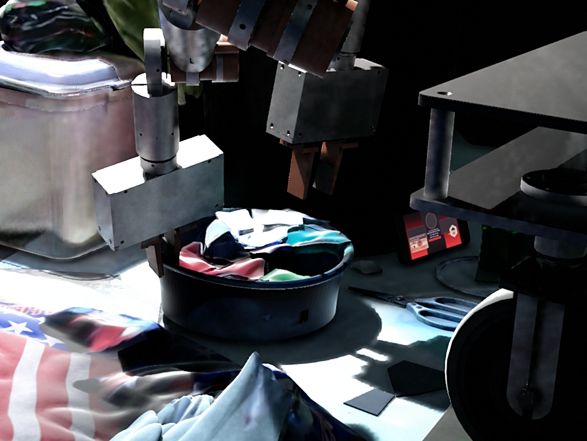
> How far from the camera would you say the spot at pixel column 540, row 407 is?
1.07 meters
> How far from the camera would you say the dark round container at pixel column 227, row 317 is?
1.37 meters
> How far from the camera would you say the spot at pixel column 433, row 377 is?
1.32 meters
> How far from the camera would you say the spot at pixel column 207, row 385 is?
1.22 meters
> How far from the camera would you say the spot at pixel column 363, row 98 is?
1.36 meters
> How far from the camera would you say the spot at pixel column 125, row 350 is?
1.34 meters
